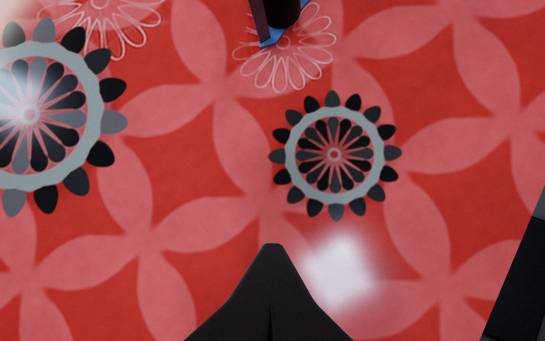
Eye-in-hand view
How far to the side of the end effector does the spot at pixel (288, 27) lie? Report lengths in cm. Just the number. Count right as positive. +0.6
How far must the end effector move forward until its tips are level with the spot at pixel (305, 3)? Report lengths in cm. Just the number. 16.9
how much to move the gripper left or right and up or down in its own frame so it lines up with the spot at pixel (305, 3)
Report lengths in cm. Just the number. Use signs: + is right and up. (+1.5, +3.1)
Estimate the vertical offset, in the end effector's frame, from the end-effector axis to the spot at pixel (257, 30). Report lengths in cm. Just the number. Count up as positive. +2.3
